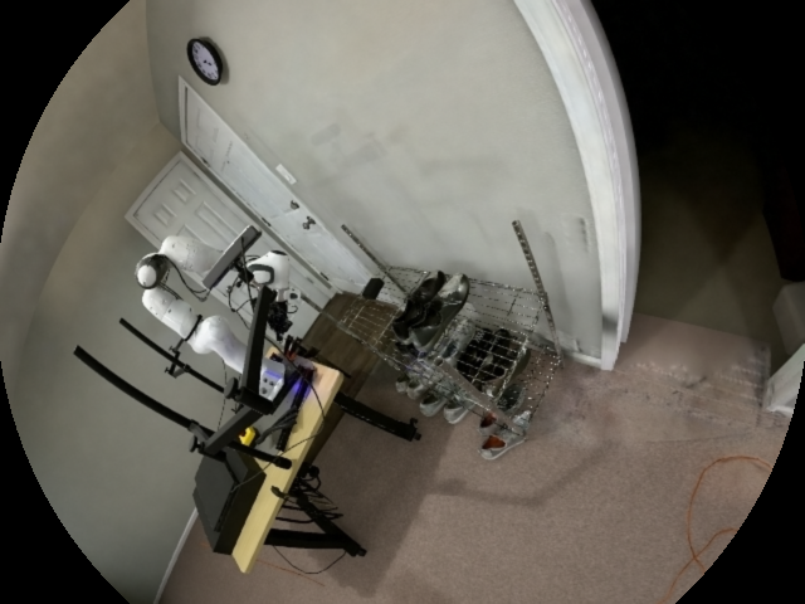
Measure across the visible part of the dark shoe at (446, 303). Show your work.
Physical size ≈ 31.3 cm
Endpoints: (416, 348), (466, 275)
Size in pixels = √((466 − 416)² + (348 − 275)²) = 88 px
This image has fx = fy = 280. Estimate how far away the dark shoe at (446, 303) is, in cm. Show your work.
Depth = focal length × physical size ÷ size in pixels = 280 × 31.3 ÷ 88 = 99.6 cm
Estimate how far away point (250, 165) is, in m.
1.32
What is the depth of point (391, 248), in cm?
130.1
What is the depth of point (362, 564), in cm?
102.0
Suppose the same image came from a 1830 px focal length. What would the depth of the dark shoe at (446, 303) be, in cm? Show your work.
Depth = focal length × physical size ÷ size in pixels = 1830 × 31.3 ÷ 88 = 650.9 cm
